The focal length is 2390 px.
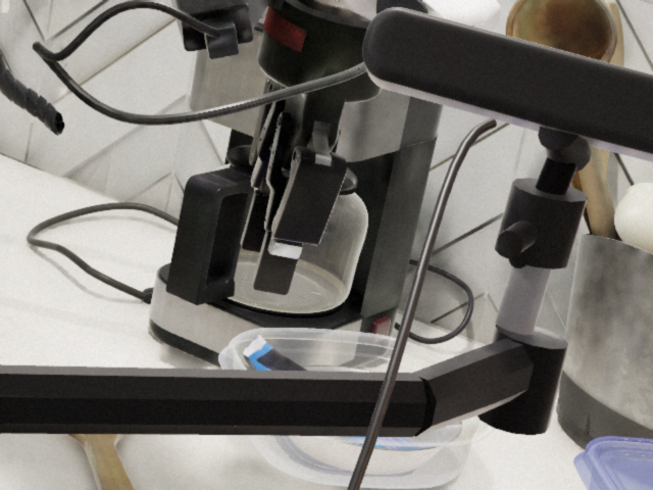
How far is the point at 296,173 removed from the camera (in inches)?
52.01

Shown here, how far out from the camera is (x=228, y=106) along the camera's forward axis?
1214mm

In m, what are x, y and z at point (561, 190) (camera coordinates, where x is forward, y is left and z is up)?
(0.943, -0.093, 0.022)

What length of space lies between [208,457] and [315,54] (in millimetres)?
335

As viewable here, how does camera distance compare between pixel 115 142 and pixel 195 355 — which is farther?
pixel 115 142

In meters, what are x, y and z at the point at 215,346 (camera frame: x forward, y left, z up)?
(1.689, 0.078, -0.072)

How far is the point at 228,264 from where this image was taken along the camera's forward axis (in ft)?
5.469

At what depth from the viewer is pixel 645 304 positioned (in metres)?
1.622

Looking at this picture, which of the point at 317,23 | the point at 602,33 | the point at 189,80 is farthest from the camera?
the point at 189,80

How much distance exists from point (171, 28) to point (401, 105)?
0.345 m

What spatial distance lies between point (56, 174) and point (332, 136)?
0.730 metres

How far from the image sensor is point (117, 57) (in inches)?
77.92

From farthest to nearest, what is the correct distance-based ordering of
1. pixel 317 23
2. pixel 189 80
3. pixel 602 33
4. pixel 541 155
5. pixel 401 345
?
pixel 189 80 → pixel 541 155 → pixel 602 33 → pixel 317 23 → pixel 401 345

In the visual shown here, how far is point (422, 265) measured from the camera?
2.839 feet

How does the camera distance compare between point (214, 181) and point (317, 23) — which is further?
point (214, 181)

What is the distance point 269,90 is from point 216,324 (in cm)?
30.2

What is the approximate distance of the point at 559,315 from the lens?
1.808 m

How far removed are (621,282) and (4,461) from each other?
0.445 meters

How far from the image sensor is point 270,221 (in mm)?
1364

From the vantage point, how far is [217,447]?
61.60 inches

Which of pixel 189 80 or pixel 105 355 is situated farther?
pixel 189 80

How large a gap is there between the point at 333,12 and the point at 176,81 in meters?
0.641

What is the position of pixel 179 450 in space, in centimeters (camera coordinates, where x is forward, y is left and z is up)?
(154.8, 9.5, -13.3)
